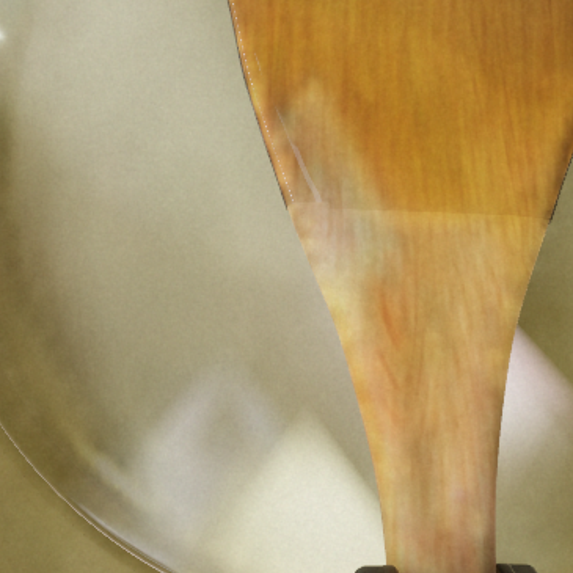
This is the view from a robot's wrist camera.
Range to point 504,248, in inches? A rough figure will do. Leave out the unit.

7

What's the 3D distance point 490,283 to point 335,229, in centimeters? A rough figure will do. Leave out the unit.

3

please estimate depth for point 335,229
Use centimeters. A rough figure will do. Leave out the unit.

17

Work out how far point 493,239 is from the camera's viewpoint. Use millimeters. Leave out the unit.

177

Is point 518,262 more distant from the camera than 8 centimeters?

Yep

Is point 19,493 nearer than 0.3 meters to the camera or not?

Yep

